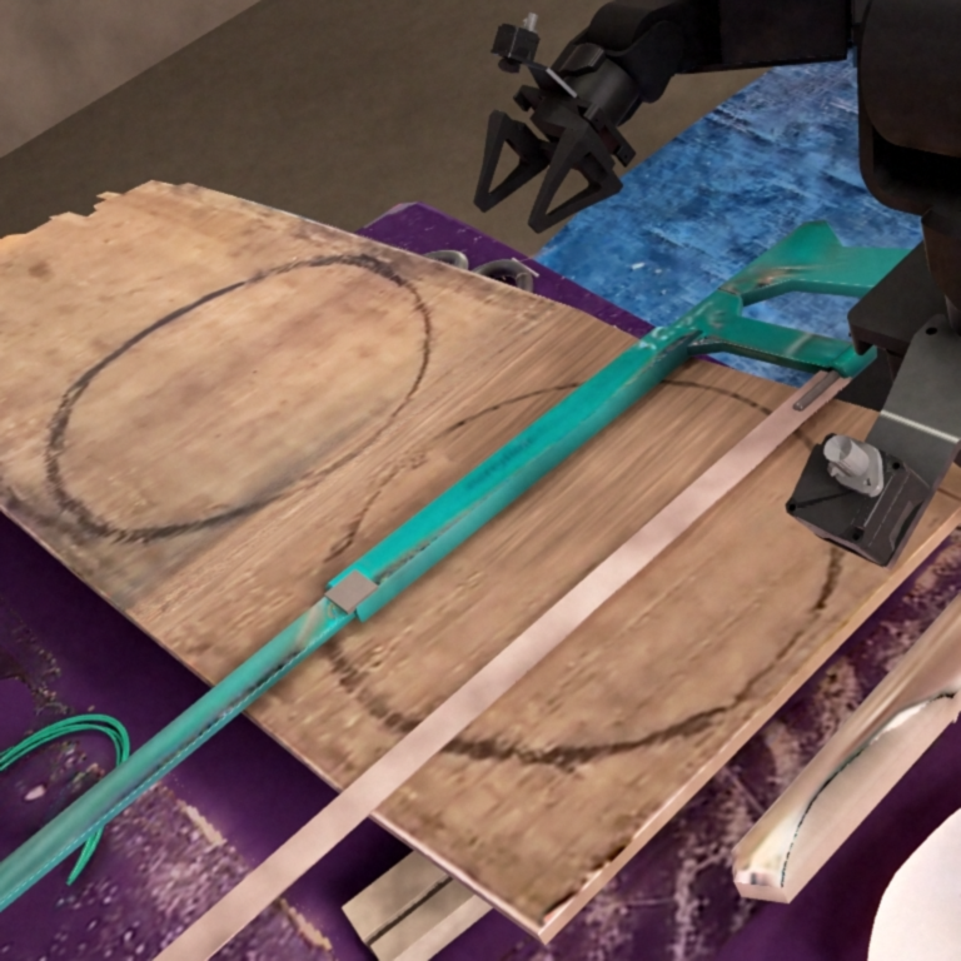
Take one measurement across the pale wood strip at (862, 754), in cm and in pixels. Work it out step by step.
True size ≈ 2.3 cm
Edge pixels: (836, 732), (895, 784)
Size in the image = sqrt((895 - 836)^2 + (784 - 732)^2) = 79 px
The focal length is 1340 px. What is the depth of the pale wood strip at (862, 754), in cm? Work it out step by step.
Distance from the camera = focal length * true size / size in the image = 1340 * 2.3 / 79 = 39.0 cm
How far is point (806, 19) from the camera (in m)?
1.07
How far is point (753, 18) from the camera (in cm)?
108.2
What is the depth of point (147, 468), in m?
0.60
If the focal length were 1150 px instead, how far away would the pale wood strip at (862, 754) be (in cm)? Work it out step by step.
Distance from the camera = focal length * true size / size in the image = 1150 * 2.3 / 79 = 33.5 cm
